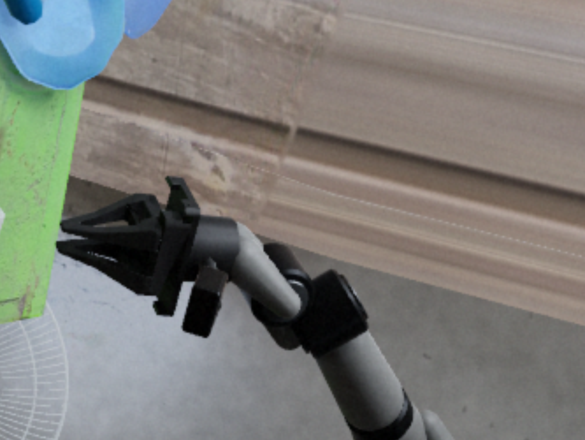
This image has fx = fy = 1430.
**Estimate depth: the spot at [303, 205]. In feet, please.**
5.7 feet

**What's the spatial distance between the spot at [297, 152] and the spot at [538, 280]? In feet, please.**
1.1 feet

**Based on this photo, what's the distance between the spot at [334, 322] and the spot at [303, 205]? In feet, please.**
1.7 feet

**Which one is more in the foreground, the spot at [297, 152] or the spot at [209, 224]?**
the spot at [209, 224]

